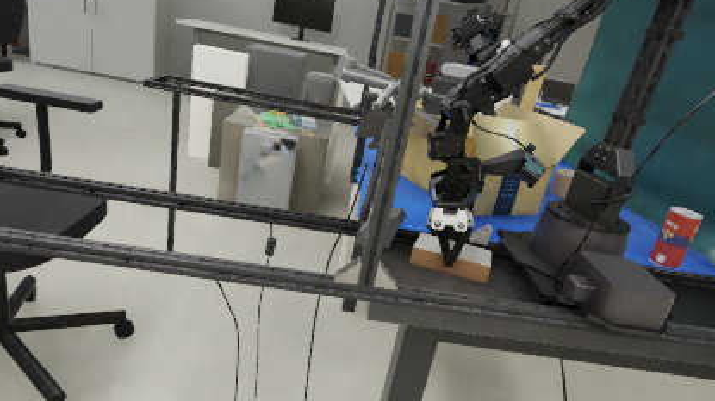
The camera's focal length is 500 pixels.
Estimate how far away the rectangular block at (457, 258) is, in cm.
70.0
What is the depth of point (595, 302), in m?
0.62
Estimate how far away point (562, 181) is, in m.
1.22
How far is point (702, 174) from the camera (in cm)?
106.1
